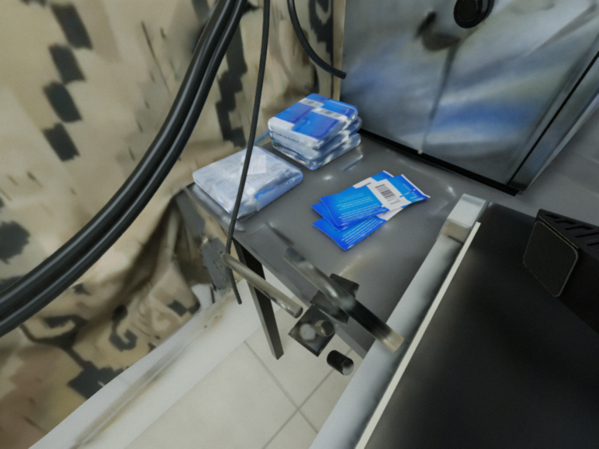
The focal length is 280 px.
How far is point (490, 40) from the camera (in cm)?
29.2
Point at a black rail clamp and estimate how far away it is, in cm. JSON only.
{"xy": [319, 325], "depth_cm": 15.1}
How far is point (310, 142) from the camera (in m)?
0.377
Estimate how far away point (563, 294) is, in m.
0.108
